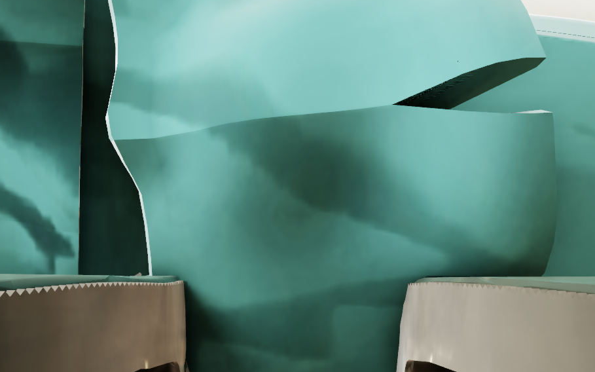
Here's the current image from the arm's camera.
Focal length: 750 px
More than 20 centimeters between the camera and point (466,182)?
[A] Yes
[B] No
B

Can you tell how far point (225,151) is from the camera?
[A] 4 centimeters
[B] 27 centimeters
[C] 14 centimeters
[D] 8 centimeters
D

How far does point (287,151) lie from the point of view of this shot?
[A] 8 centimeters
[B] 14 centimeters
[C] 26 centimeters
A

